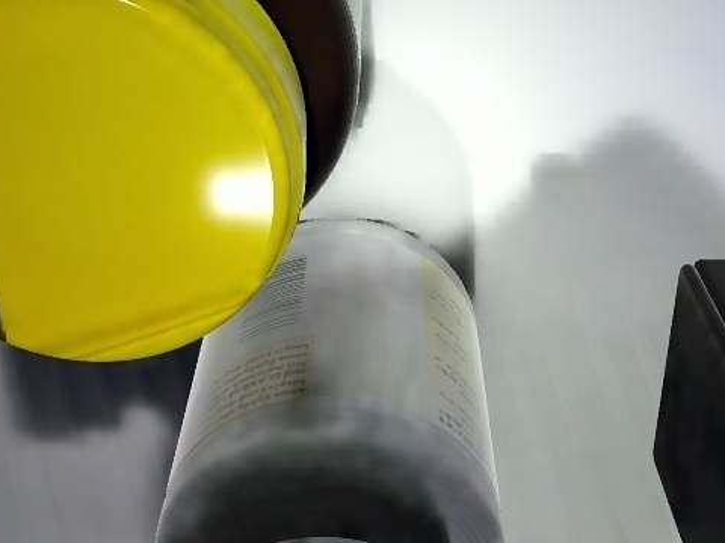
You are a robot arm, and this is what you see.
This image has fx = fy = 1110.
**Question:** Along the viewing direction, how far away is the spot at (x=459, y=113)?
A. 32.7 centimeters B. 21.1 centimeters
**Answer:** B

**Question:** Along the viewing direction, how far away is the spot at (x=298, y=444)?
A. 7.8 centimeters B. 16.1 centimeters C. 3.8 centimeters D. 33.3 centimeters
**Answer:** B

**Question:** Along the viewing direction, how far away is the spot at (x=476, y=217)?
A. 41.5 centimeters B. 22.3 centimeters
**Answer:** B

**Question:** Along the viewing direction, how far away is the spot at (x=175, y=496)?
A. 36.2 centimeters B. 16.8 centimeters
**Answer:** B

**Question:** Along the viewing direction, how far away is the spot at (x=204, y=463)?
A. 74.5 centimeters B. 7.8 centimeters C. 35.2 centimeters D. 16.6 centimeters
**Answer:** D

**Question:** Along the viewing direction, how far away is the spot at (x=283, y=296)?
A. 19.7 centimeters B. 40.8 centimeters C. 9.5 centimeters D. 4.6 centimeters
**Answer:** A

